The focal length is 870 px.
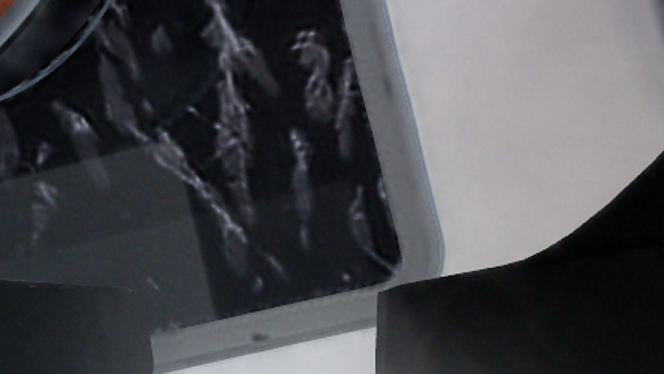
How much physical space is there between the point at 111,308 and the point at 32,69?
0.076 meters

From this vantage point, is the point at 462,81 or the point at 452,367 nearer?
the point at 452,367

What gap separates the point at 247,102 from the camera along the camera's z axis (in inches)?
6.44

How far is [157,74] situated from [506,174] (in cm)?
6.9

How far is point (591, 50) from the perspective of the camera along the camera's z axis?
0.527 feet

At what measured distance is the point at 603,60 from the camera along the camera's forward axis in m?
0.161

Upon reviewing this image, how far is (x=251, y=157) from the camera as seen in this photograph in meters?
0.164

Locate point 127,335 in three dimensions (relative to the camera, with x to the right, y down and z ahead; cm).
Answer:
(-2.1, 1.5, 8.8)

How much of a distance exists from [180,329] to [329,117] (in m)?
0.049

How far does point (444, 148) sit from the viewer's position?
6.45 inches

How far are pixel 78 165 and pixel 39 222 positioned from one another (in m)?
0.013

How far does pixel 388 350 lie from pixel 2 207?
0.115 metres

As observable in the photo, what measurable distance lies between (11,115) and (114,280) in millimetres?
38

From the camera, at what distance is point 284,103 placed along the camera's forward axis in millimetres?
163

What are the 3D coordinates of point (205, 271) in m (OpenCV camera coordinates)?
(-0.024, 0.016, 0.165)

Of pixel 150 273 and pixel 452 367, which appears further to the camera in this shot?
pixel 150 273

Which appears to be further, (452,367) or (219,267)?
(219,267)

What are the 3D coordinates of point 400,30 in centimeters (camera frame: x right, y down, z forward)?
(1.3, -3.0, 16.5)

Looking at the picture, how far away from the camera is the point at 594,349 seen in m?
0.023

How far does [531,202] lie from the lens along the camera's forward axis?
0.162 m

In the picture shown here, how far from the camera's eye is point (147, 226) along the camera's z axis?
16.6 cm
